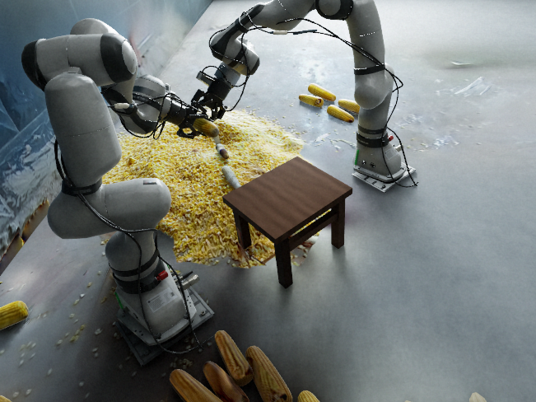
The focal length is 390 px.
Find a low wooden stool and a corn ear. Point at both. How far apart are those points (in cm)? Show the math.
Low wooden stool: pixel (272, 208), depth ≈ 110.0 cm
Corn ear: pixel (278, 399), depth ≈ 85.5 cm
Difference in the image plane ≈ 39.5 cm
Depth difference = 110.0 − 85.5 = 24.5 cm
Straight-line distance = √(difference in the image plane² + depth difference²) = √(39.5² + 24.5²) = 46.5 cm
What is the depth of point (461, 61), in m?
2.567
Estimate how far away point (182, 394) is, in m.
0.888
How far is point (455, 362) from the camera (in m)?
0.970
